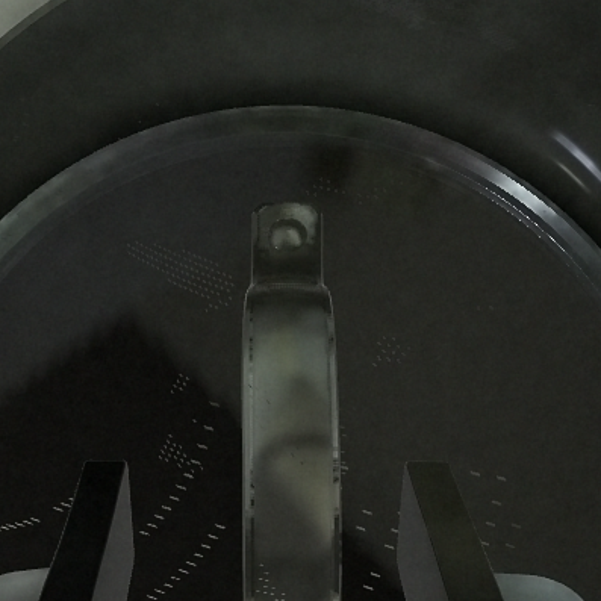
> Which of the two, the surface at <332, 24> or the surface at <20, 586>, is further from the camera?
Options: the surface at <332, 24> | the surface at <20, 586>
the surface at <332, 24>
> How far from the surface at <327, 70> is the surface at <332, 24>? No need to be exact.
0.01 metres
> Estimate depth: the surface at <276, 82>.
Options: 0.21 metres | 0.59 metres | 0.13 metres | 0.35 metres
0.21 metres
> Quick sanity check: the surface at <327, 70> more than 0.11 metres out from the camera?
Options: Yes | No
Yes
> How far does the camera sit from the surface at <230, 53>?
Options: 0.21 metres | 0.11 metres
0.21 metres
